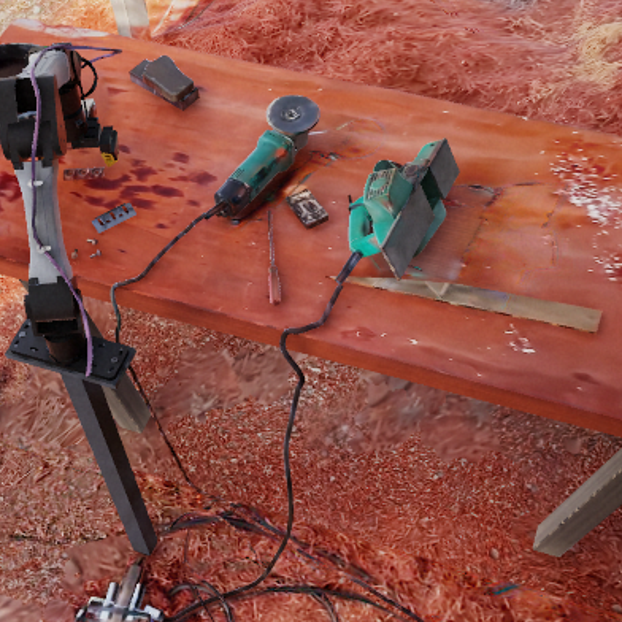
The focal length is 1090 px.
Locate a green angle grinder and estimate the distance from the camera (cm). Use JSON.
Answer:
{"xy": [292, 134], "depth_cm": 205.4}

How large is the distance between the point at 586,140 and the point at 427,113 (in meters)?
0.313

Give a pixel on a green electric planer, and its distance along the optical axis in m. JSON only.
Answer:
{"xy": [419, 186], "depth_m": 1.907}

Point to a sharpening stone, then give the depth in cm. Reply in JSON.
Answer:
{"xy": [159, 76], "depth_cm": 221.8}

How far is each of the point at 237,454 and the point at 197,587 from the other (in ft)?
1.135

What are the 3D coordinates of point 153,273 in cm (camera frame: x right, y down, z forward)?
(-28.5, -6.7, 197.2)

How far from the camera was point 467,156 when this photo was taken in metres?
2.112

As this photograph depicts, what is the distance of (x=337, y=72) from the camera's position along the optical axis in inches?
118.93

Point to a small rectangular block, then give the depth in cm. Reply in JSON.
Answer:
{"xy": [311, 208], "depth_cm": 203.4}

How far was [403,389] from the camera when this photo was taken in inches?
106.17

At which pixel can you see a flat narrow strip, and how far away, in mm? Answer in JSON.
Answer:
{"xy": [426, 291], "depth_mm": 1914}

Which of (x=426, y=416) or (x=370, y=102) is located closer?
(x=370, y=102)

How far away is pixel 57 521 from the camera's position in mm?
2540

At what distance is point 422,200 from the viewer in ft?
6.294

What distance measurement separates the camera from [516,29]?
3.513 meters

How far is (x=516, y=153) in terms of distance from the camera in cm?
211.1

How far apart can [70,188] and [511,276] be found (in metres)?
0.856

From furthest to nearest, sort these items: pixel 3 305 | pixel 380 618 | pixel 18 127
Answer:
pixel 3 305 → pixel 380 618 → pixel 18 127

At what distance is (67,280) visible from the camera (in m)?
1.733

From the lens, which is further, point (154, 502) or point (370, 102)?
point (154, 502)

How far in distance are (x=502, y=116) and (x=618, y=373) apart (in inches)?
24.66

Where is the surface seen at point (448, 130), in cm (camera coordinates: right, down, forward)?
(26.9, -35.3, 215.5)
